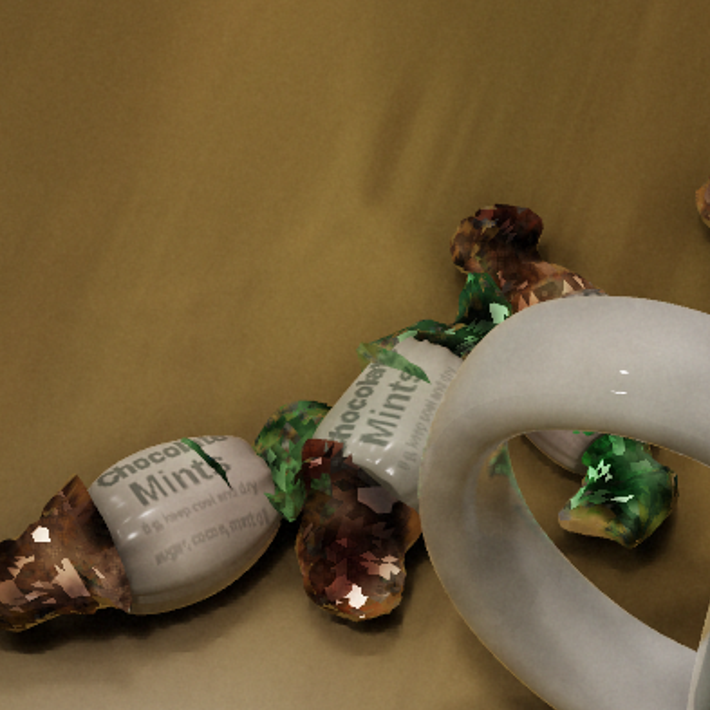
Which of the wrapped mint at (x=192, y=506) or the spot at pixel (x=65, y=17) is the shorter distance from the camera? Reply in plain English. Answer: The wrapped mint at (x=192, y=506) is the nearer one.
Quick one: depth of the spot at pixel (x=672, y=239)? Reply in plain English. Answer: About 0.401 m from the camera.
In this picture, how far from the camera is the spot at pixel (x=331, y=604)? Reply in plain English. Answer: Somewhere near 0.355 m.
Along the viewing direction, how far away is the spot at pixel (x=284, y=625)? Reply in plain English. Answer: I'd estimate 0.360 m.
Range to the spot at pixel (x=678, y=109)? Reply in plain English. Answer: Close to 0.414 m.
